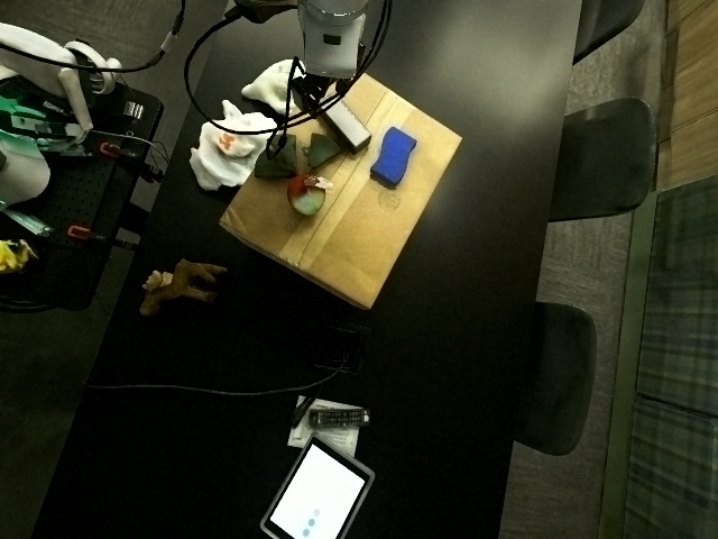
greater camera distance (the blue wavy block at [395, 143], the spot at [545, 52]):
The spot at [545, 52].
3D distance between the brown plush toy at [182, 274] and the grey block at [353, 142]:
55 cm.
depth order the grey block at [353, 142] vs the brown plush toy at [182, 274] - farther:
The brown plush toy.
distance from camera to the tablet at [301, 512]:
72 cm.
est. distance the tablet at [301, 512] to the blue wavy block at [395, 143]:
92 cm.
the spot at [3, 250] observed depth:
64 cm.
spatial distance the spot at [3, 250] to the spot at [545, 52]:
175 cm.
